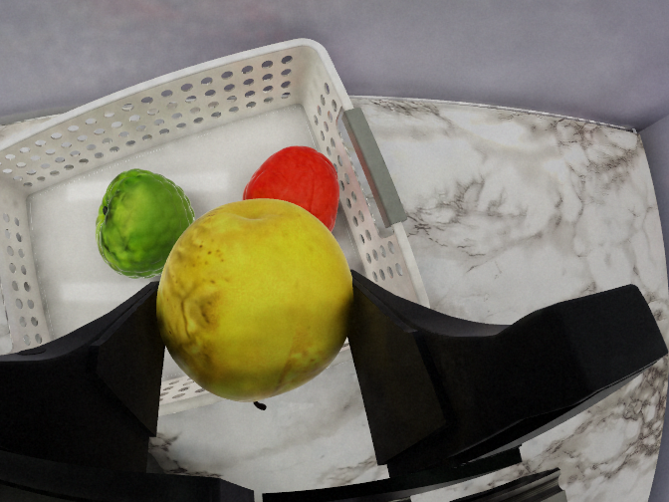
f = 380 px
Operator: Depth reading at the green round fake fruit at <142, 205>, in m? Tell me briefly.
Robot: Roughly 0.210 m from the viewpoint.
Operator: How far does the yellow fake fruit at <245, 273> lie from the point of view of this shot, in m? Tell me briefly.
Robot: Approximately 0.105 m.
Operator: The point at <605, 25> — depth, in m? Tell me briefly.
Robot: About 0.222 m from the camera.
